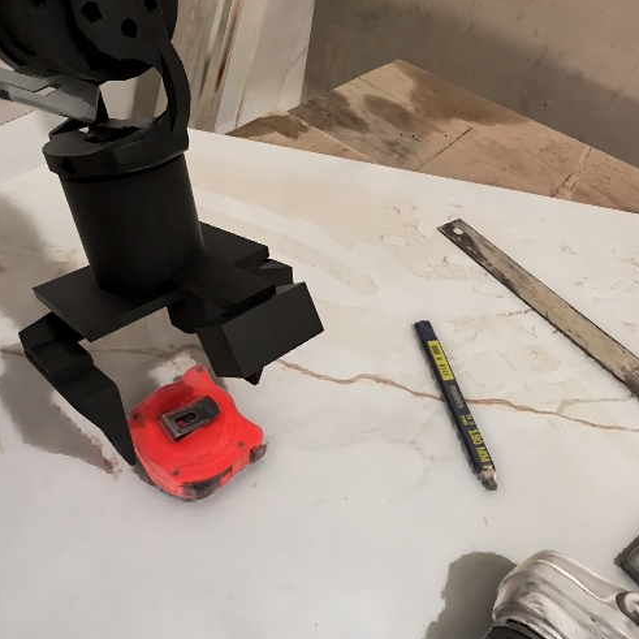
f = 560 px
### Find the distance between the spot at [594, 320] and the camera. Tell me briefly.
Roughly 0.517 metres.

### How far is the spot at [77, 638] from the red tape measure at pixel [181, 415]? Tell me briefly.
It's about 0.128 metres.

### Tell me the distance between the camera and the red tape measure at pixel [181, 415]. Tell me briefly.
About 0.332 metres.

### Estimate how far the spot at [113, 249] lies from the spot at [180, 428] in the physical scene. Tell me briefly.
Around 0.124 metres, point to point.

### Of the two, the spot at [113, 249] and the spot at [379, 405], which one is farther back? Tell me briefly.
the spot at [379, 405]

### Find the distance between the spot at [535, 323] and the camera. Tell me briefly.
Roughly 0.502 metres.

